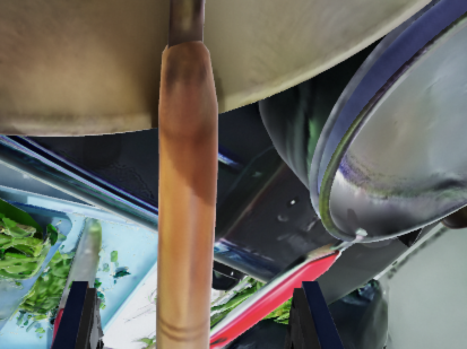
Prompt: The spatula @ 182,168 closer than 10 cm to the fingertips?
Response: yep

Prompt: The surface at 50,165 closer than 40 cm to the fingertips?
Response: yep

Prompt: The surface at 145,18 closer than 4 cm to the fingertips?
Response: nope

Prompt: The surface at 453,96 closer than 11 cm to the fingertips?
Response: nope

